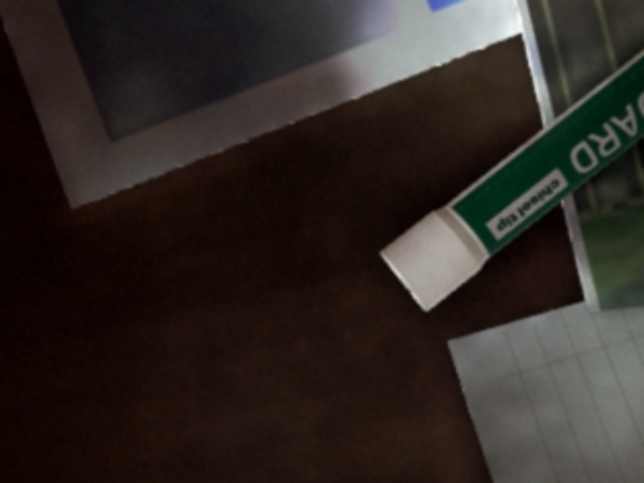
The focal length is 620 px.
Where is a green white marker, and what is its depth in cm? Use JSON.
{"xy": [479, 226], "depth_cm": 14.1}
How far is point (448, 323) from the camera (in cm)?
15.8
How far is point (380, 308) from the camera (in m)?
0.158
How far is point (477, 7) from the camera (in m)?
0.161
